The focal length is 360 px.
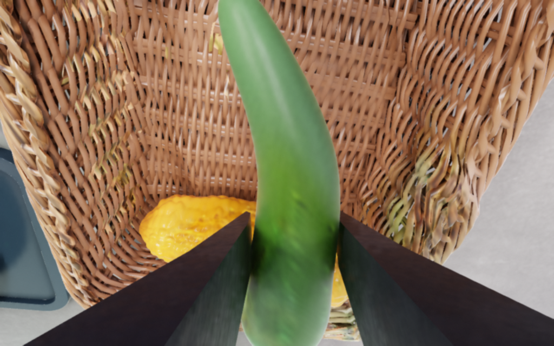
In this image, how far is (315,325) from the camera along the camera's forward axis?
11.6 cm

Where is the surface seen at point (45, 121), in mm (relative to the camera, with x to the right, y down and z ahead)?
(-96, -22, 149)

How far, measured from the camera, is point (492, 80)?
0.454 feet

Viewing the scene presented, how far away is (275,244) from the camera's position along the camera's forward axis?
98 mm

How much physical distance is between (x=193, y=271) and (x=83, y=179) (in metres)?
0.128

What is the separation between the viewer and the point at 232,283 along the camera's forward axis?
90 millimetres

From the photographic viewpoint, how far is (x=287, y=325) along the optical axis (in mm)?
112

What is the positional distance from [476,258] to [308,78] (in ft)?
0.686

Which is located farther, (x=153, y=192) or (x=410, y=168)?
(x=153, y=192)

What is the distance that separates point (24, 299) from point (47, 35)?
26.1cm

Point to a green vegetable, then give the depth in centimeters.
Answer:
[301, 191], 8.7 centimeters

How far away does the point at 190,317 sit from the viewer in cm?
6.1

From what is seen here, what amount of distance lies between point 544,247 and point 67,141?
33.1 centimetres

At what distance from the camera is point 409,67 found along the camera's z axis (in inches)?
7.03

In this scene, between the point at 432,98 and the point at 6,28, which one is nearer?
the point at 6,28

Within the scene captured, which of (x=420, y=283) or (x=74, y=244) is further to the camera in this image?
(x=74, y=244)

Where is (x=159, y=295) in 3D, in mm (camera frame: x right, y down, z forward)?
(-21, 22, 64)

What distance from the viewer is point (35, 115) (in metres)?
0.140
